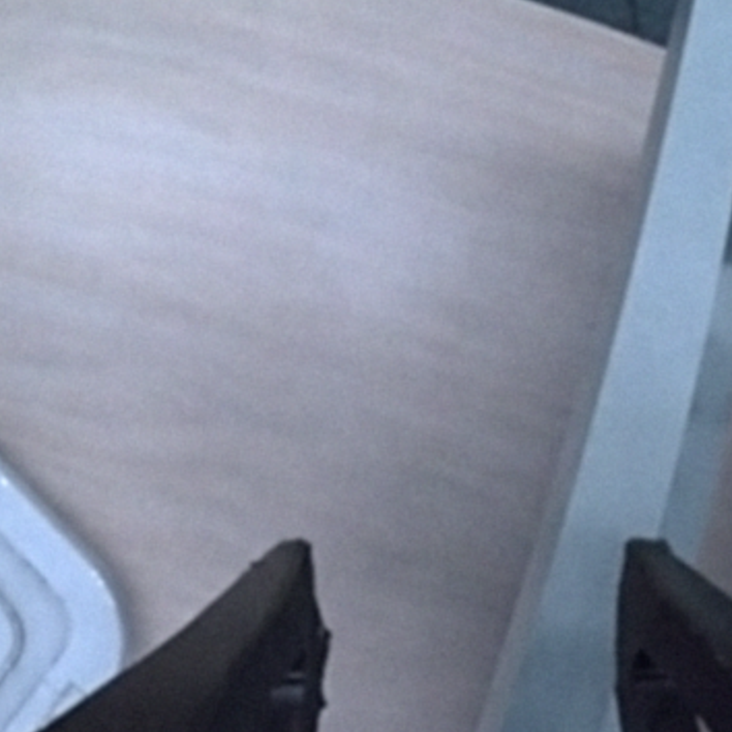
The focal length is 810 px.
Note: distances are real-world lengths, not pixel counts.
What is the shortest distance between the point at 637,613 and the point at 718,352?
0.249m

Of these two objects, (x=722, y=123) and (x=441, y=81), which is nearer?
(x=722, y=123)

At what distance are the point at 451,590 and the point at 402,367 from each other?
85mm

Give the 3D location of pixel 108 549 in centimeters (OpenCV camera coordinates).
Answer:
(-9.7, 6.6, 28.8)

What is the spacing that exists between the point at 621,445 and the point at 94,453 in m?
0.230

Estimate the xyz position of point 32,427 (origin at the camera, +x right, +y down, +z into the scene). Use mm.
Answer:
(-131, 21, 301)

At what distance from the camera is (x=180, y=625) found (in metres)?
0.281

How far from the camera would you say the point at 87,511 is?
0.292m

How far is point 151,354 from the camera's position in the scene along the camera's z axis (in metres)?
0.308

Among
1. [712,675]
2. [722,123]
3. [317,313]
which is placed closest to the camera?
[712,675]

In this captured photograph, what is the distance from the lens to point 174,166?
33.1cm

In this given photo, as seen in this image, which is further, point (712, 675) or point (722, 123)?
point (722, 123)

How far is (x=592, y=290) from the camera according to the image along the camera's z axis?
0.316 metres

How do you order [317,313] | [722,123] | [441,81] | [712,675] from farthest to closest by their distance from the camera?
1. [441,81]
2. [317,313]
3. [722,123]
4. [712,675]

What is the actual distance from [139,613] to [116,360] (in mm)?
97

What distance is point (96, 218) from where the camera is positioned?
324mm

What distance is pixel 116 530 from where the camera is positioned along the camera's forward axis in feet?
0.951

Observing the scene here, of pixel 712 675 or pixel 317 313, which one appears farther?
pixel 317 313

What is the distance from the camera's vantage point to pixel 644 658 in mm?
83

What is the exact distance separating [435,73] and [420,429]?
15.9 cm

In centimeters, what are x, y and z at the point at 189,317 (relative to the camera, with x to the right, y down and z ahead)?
(-6.9, -2.0, 31.2)

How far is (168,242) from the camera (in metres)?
0.321

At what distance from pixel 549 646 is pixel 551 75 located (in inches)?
11.65
